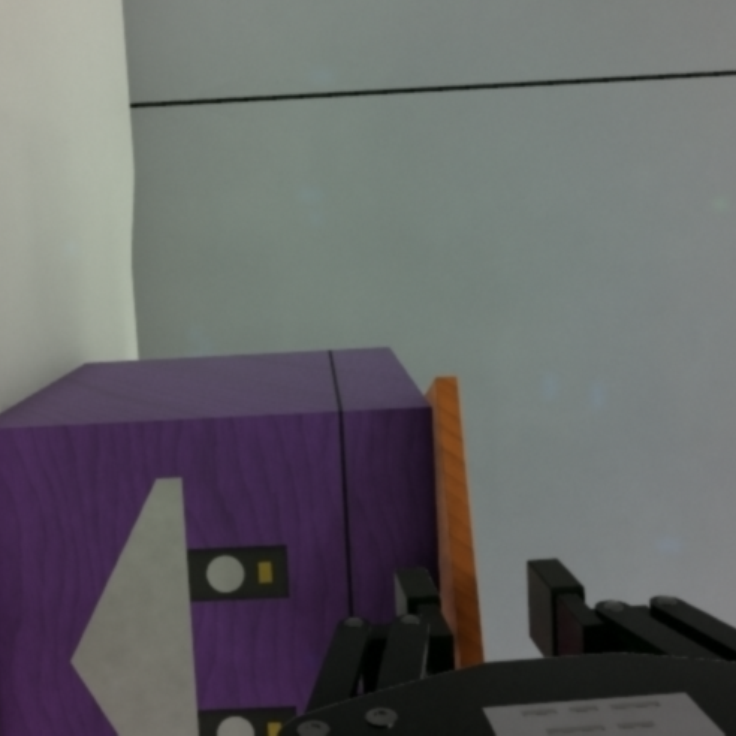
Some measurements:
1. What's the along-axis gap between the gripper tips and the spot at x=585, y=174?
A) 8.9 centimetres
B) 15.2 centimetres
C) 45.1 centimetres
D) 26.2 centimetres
D
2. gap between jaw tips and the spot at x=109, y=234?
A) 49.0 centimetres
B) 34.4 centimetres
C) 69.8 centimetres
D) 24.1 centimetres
D
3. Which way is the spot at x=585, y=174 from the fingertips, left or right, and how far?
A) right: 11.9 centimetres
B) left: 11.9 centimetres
A
